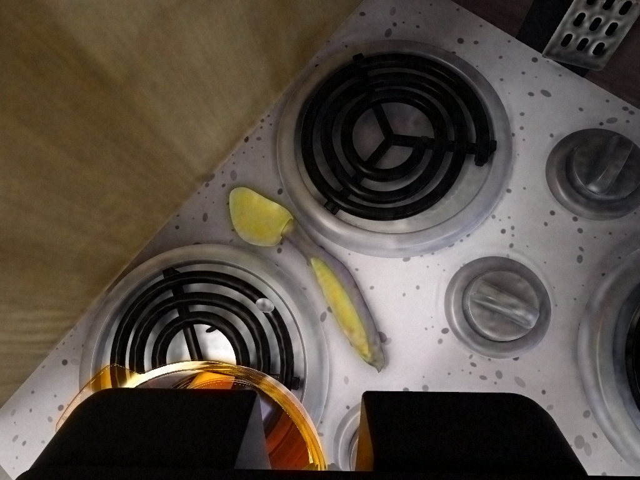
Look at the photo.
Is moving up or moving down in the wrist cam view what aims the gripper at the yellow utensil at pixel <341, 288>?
up

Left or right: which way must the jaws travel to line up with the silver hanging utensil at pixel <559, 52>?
right

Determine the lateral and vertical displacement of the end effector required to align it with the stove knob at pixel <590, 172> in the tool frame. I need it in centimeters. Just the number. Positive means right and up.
(14.1, 7.3)

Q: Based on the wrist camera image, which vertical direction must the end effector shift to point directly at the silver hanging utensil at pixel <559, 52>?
up

